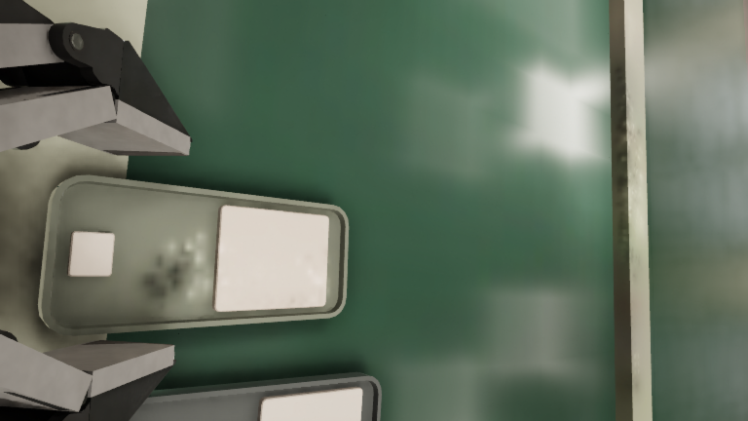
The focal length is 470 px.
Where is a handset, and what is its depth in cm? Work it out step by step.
Position in the image: (281, 255)
Edge pixels: (42, 251), (346, 281)
Span in pixels = sqrt((346 - 42)**2 + (281 - 251)**2) = 305 px
Physical span ~ 11.5 cm
Distance = focal length * physical span / span in pixels = 470 * 11.5 / 305 = 17.7 cm
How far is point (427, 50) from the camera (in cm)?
27.6
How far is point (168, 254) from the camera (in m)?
0.167
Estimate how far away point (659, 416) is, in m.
0.436
